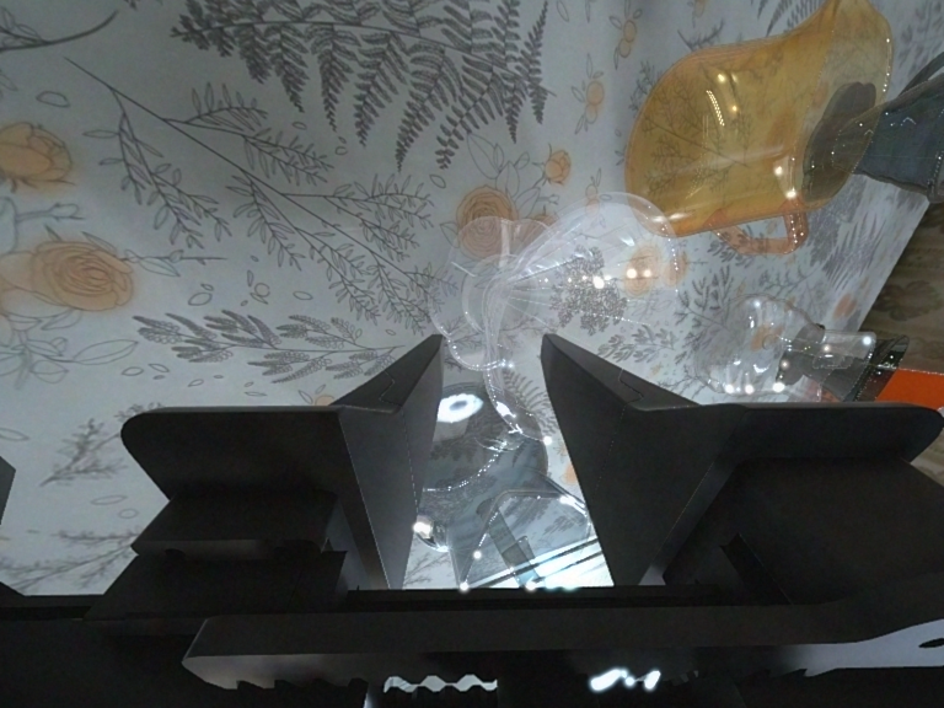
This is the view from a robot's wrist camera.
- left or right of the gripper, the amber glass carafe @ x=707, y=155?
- Right.
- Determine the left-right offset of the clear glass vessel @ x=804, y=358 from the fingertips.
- 0.27 meters to the right.
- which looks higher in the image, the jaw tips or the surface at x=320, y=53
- The surface at x=320, y=53.
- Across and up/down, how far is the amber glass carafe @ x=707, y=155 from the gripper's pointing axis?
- 0.12 meters to the right, then 0.06 meters up.
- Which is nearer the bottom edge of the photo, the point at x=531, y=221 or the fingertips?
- The fingertips.
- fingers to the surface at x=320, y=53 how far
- 0.14 meters.
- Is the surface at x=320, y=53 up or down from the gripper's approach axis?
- Up.
